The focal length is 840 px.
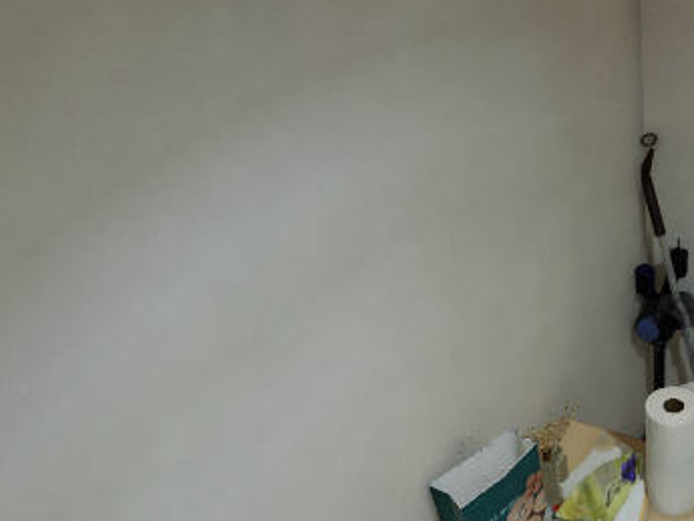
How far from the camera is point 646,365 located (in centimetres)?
257.6

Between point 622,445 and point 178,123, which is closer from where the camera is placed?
point 178,123

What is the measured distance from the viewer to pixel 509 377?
1.798m

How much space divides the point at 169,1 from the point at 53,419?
468mm

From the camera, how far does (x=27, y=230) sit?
86.6 cm

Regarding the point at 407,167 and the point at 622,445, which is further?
the point at 622,445

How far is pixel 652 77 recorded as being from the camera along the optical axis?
6.792 feet

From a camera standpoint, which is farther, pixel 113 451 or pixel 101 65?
pixel 113 451

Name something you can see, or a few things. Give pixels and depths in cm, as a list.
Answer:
- green paper bag (509,517): 161.4 cm

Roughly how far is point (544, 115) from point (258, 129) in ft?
2.645

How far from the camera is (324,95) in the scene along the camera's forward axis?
3.860ft

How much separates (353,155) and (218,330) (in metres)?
0.336

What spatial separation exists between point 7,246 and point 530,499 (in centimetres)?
117.4

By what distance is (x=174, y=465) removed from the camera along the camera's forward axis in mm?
1067

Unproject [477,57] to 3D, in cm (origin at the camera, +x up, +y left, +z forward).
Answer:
(34.6, -22.7, 146.6)

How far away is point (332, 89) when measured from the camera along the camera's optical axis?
1.188m

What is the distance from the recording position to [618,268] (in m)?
2.208

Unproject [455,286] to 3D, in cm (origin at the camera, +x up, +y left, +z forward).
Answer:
(-4.9, -20.2, 154.4)
